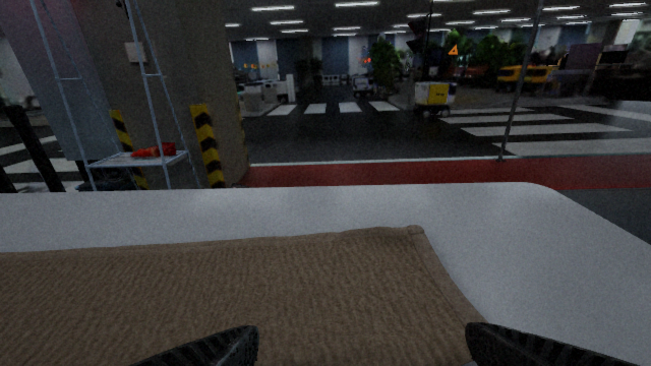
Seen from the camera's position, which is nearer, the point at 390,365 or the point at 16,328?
the point at 390,365

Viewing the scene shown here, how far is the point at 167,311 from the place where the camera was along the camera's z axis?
0.23 meters

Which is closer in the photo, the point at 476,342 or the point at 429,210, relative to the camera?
the point at 476,342

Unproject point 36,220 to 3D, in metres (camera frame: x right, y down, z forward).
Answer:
(-0.456, 0.058, 0.396)

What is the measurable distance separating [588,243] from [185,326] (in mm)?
442

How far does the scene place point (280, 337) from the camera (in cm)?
20.1

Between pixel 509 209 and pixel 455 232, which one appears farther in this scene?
pixel 509 209

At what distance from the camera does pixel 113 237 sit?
34.6cm

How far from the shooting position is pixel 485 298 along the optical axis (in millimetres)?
235

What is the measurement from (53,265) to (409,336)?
38.8 centimetres

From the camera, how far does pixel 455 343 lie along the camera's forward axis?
18.2 centimetres

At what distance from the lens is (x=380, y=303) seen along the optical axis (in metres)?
0.22

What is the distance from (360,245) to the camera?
293 millimetres

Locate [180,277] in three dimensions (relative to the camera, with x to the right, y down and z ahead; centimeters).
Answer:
(-15.3, 9.9, 26.5)

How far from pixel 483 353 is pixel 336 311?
0.525ft

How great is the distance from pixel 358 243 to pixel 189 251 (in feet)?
0.67

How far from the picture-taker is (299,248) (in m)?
0.30
